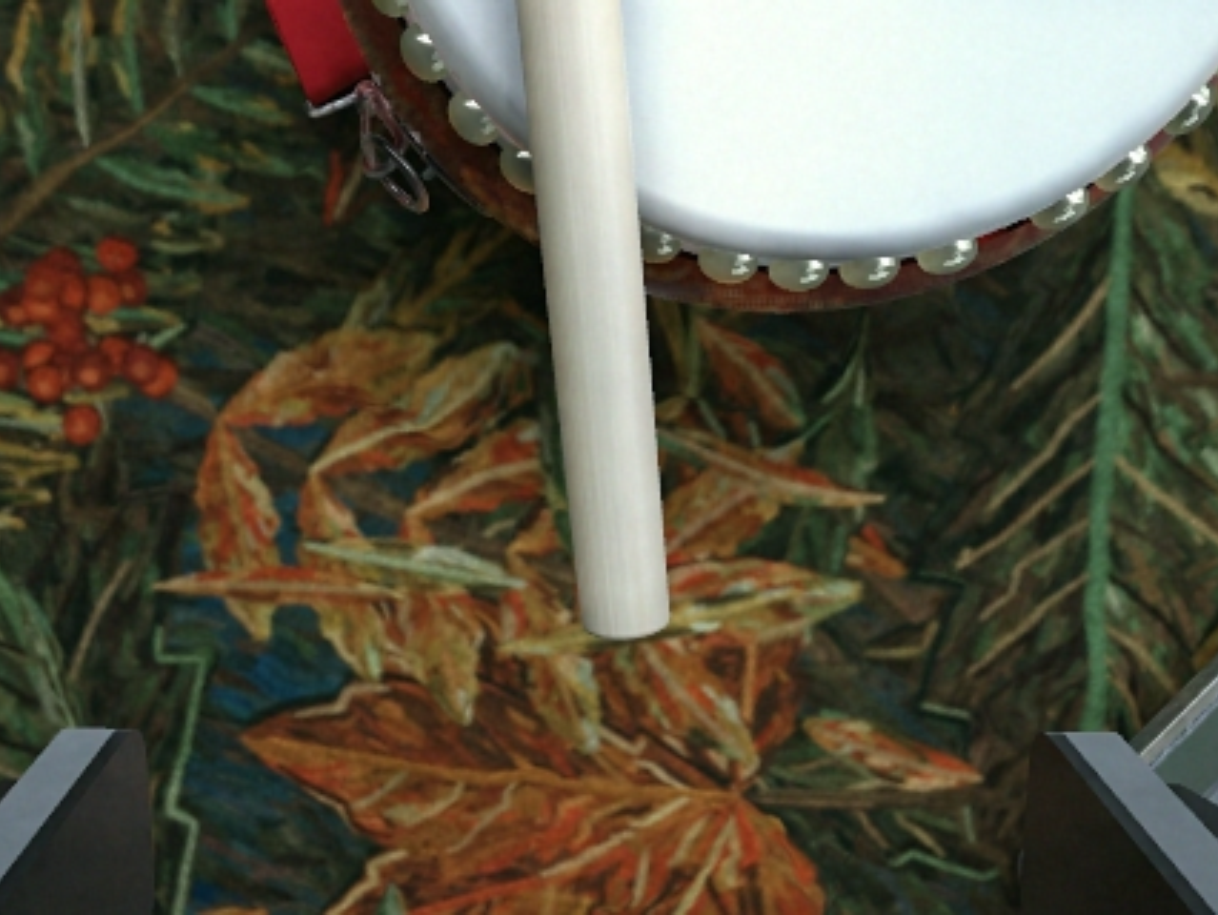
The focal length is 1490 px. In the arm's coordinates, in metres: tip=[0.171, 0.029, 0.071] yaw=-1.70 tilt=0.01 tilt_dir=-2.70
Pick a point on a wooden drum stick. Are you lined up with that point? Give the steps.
Wooden drum stick: pixel (578, 150)
Spot straight below the gripper: (572, 531)
Gap right in the picture ≈ 0.000 m
Gap up in the picture ≈ 0.063 m
Picture right, in the arm's axes = (cos(yaw), sin(yaw)) = (cos(-1.70), sin(-1.70)) = (-0.129, -0.992)
Picture up, in the arm's axes = (-sin(yaw), cos(yaw)) = (0.992, -0.129)
Move = gap right × picture right + gap up × picture up = 0.000 × (-0.129, -0.992) + 0.063 × (0.992, -0.129) = (0.062, -0.008) m
Goal = tip + move = (0.171, 0.029) + (0.062, -0.008) = (0.233, 0.021) m
Length of the move = √(0.062² + (-0.008)²) = 0.063 m
Lined up (within 0.02 m)? 0.063 ≥ 0.02, so no
